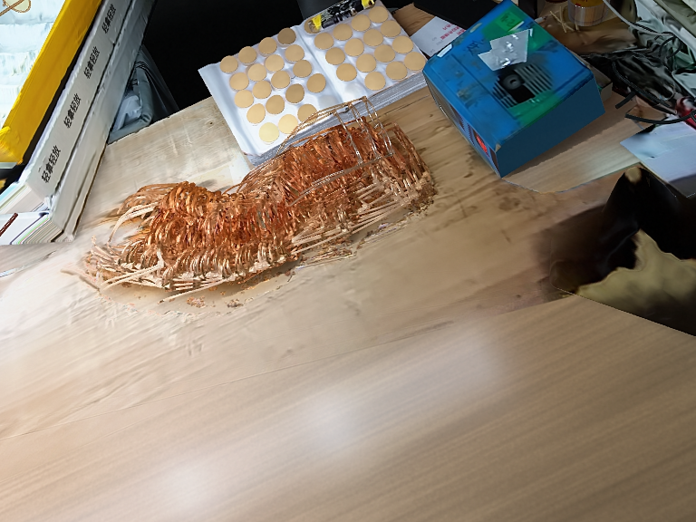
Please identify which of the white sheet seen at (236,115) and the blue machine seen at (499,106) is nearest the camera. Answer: The blue machine
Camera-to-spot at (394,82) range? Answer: 1.26 m
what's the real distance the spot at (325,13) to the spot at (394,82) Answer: 0.24 m
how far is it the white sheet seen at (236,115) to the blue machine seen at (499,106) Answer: 0.49 m
